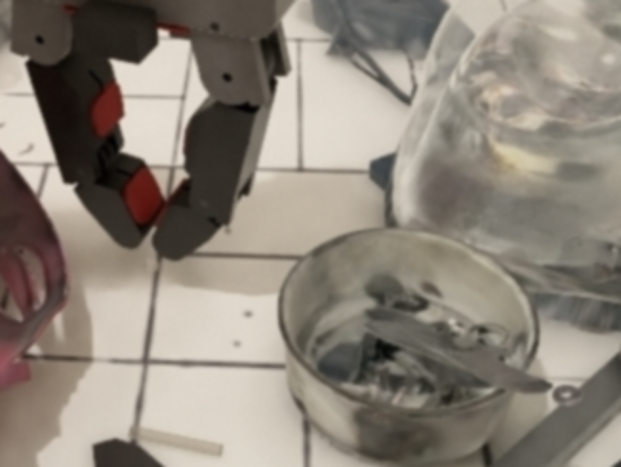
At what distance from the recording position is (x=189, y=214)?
23.79 inches

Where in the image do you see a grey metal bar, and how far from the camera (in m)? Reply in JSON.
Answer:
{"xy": [597, 393], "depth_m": 0.591}

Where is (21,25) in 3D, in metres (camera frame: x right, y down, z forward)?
(-0.170, -0.122, 0.552)

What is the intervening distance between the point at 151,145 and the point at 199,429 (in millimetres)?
282

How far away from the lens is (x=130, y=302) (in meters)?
0.640

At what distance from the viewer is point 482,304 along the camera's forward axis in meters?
0.623

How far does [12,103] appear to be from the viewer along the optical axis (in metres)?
0.808

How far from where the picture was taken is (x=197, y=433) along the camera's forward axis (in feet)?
1.854

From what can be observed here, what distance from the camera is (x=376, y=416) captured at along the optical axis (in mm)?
526

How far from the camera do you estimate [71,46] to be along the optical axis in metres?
0.561

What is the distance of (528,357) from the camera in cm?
54.8

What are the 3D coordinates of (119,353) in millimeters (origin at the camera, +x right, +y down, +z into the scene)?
(-121, 75, 606)
